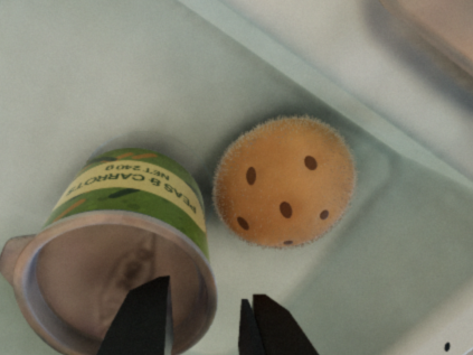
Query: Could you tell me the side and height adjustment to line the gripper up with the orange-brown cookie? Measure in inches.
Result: Slide 1.4 in right and 0.9 in up.
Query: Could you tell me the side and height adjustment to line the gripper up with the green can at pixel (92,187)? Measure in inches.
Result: Slide 1.5 in left and 1.2 in up.
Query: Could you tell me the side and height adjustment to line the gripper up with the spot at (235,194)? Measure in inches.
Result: Slide 0.5 in right and 0.8 in up.
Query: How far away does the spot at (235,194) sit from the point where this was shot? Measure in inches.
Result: 5.4 in from the camera.
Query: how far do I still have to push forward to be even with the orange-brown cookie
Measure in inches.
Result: It's 1.3 in.
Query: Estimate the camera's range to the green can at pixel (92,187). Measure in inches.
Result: I'd estimate 4.8 in.
